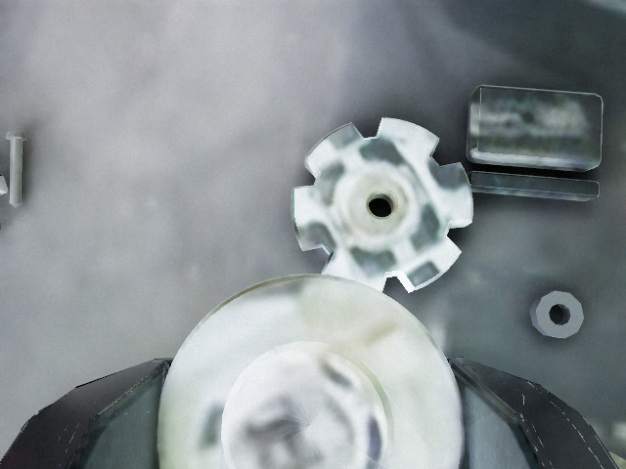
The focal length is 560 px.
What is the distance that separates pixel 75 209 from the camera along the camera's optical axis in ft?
0.456

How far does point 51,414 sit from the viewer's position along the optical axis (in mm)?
62

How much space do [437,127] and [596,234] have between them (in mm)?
46

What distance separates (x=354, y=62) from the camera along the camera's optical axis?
0.142m

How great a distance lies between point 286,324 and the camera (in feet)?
0.267

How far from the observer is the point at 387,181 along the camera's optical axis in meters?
0.130

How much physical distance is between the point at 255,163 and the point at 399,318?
71mm

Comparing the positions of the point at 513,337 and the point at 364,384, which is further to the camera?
the point at 513,337

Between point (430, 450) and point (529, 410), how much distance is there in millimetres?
19

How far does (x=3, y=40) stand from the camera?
145 millimetres

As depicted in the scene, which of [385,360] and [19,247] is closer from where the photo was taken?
[385,360]

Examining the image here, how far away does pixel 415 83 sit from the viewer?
5.54 inches

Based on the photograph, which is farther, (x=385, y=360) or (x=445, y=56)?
(x=445, y=56)

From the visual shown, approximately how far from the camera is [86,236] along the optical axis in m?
0.138

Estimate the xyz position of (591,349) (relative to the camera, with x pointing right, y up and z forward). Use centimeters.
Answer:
(6.5, -2.7, 13.2)

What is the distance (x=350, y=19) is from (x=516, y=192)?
0.060 m

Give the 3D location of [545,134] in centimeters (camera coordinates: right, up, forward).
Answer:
(5.4, 2.3, 13.1)
